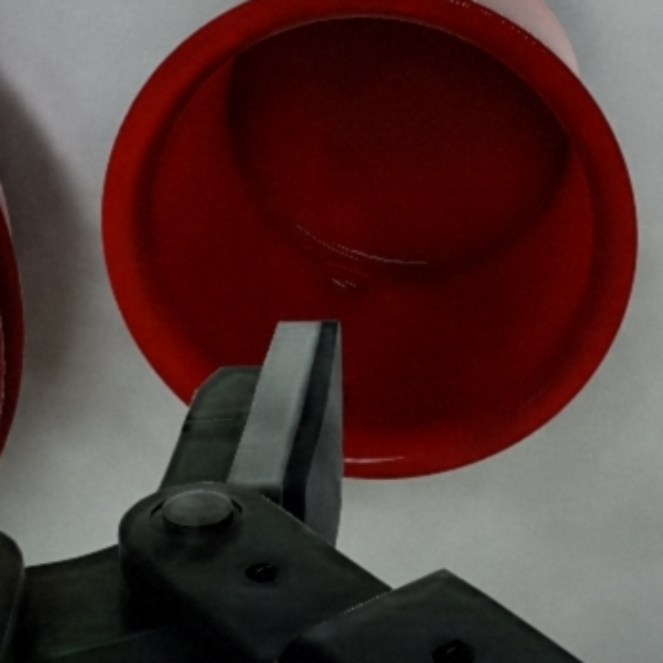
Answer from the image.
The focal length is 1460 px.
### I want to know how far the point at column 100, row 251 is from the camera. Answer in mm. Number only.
349

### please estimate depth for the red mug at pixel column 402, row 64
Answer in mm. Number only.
317

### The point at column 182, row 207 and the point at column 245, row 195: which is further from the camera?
point at column 245, row 195

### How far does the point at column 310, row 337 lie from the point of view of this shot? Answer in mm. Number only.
147

